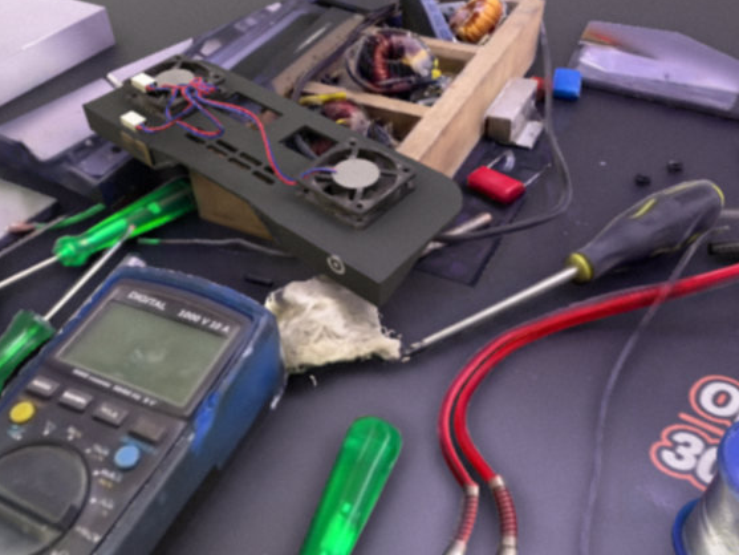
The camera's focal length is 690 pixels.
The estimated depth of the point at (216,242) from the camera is 365 mm.
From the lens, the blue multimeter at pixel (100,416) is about 234 mm away.
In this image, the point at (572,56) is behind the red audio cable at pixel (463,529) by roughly 266 mm.
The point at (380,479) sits 252 mm from the camera.
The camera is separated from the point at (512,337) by 313 mm.
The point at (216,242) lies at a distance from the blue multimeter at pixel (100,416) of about 147 mm.
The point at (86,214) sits 386 mm from the camera.
